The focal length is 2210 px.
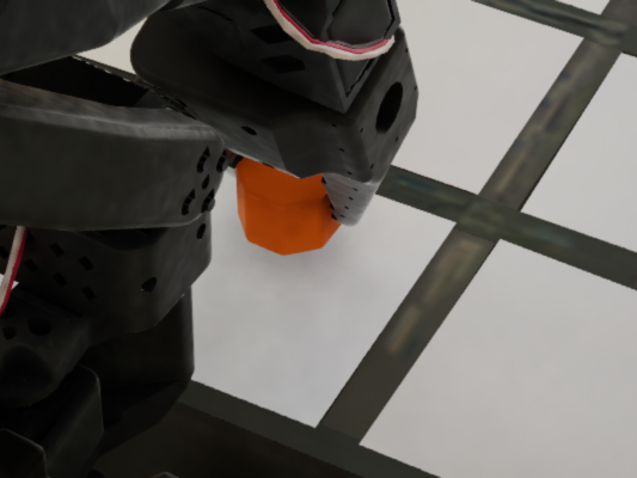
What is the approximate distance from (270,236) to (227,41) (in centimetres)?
11.1

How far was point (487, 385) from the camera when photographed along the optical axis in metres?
0.629

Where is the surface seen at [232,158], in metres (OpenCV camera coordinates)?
(-0.025, -0.023, 0.639)

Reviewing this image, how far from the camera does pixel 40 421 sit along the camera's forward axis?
515 millimetres

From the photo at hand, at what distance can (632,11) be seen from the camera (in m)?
0.746

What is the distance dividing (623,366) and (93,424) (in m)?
0.175

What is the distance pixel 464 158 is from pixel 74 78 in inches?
8.79

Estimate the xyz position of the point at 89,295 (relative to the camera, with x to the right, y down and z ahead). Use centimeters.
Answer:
(-5.3, 1.3, 51.4)

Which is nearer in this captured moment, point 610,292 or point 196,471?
point 196,471

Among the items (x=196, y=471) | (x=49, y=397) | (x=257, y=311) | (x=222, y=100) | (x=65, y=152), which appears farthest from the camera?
(x=257, y=311)

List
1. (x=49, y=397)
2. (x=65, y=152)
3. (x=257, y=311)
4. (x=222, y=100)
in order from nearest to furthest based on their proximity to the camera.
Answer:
1. (x=65, y=152)
2. (x=49, y=397)
3. (x=222, y=100)
4. (x=257, y=311)

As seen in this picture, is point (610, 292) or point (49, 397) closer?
point (49, 397)

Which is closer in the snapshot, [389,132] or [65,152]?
[65,152]

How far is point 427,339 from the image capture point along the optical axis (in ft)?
2.105

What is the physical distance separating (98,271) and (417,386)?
0.496 feet

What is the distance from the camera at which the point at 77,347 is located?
1.708ft

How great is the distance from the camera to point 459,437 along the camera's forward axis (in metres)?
0.616

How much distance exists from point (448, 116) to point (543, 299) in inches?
3.29

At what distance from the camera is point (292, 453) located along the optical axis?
612mm

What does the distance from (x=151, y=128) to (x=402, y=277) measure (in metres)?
0.211

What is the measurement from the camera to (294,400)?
625 mm

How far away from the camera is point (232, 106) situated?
557 millimetres

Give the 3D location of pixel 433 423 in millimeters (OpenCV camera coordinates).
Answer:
(32, 52, 619)
